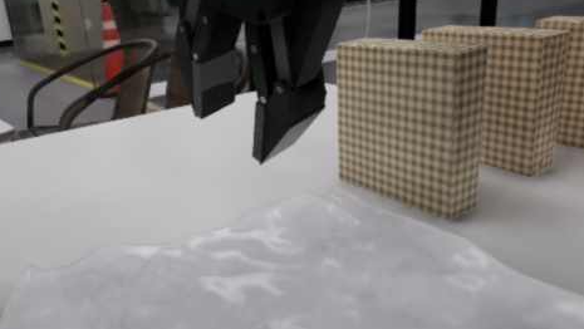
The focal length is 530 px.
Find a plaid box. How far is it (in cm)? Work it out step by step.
Position in the image: (421, 102)
Endpoints: (403, 203), (412, 40)
Apparent size = sqrt((412 - 403)^2 + (203 - 40)^2) = 163 px
Physical size: about 10.5 cm
Depth = focal length * physical size / apparent size = 530 * 10.5 / 163 = 34.1 cm
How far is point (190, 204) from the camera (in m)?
0.389
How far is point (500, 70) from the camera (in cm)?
37.9
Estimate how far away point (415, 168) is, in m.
0.340
